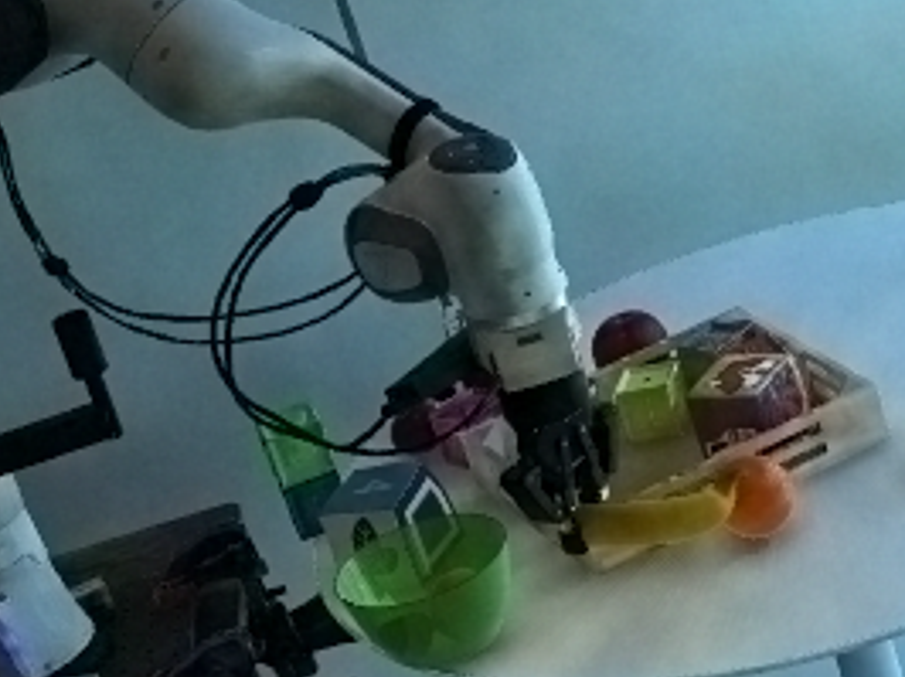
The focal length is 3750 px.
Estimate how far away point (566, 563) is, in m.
3.296
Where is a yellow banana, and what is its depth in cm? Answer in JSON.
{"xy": [634, 518], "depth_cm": 308.4}
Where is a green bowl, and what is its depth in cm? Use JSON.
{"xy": [406, 607], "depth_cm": 311.4}
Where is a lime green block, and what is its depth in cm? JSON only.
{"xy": [648, 396], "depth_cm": 344.0}
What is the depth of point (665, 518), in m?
3.079
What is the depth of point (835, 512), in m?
3.247
